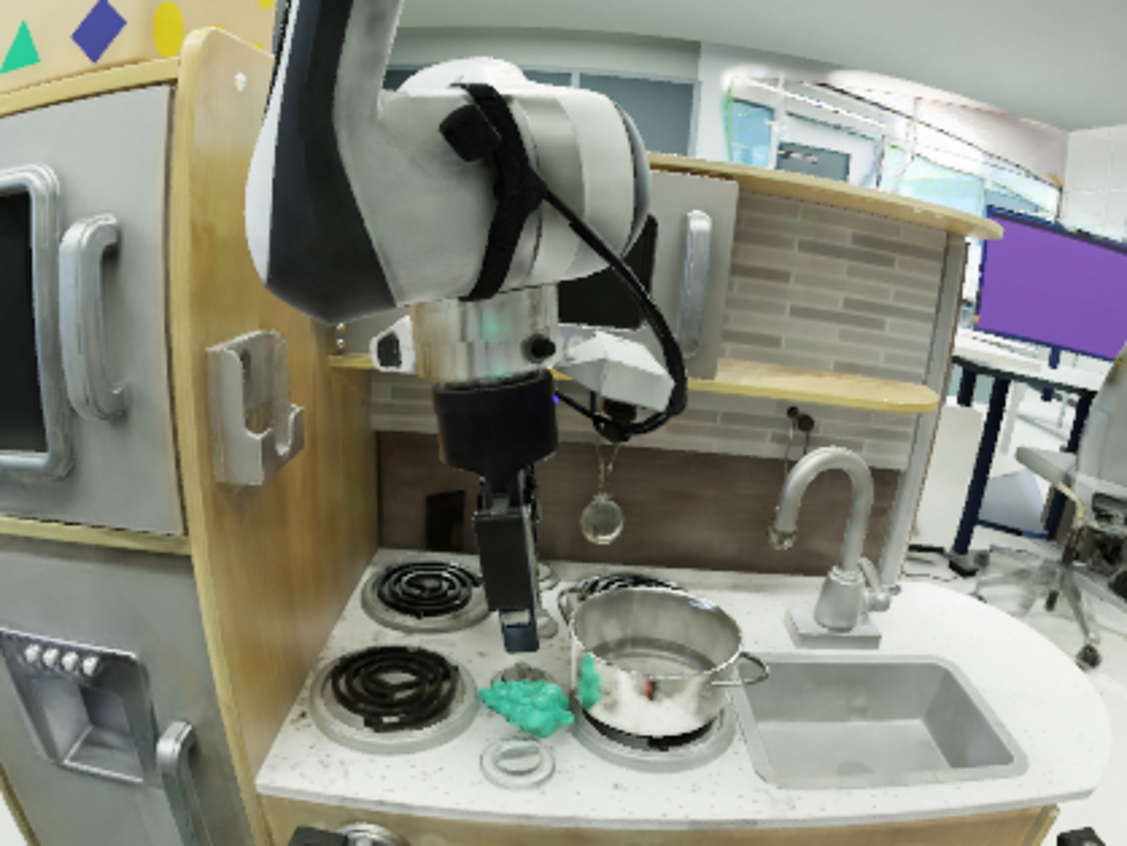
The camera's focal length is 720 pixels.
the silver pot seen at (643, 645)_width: 138 mm
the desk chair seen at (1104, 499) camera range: 1627 mm
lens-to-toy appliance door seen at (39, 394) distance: 325 mm
